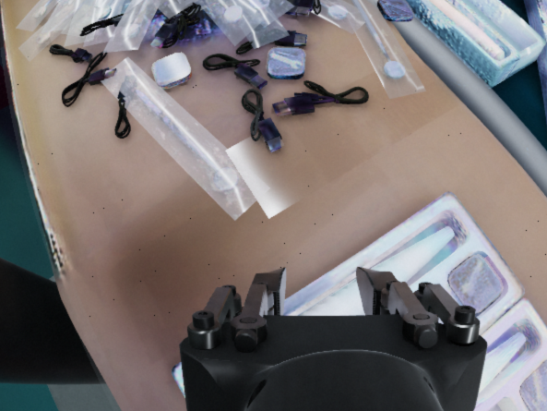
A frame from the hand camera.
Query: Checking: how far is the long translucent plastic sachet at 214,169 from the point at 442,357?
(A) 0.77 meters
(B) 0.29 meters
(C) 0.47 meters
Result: B
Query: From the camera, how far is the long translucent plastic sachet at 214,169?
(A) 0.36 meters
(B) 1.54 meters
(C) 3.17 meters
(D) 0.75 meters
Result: A
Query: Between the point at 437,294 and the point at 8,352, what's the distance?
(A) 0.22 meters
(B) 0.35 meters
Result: B
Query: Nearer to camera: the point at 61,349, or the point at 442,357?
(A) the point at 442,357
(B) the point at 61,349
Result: A
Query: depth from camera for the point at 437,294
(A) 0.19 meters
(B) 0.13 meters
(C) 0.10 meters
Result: B
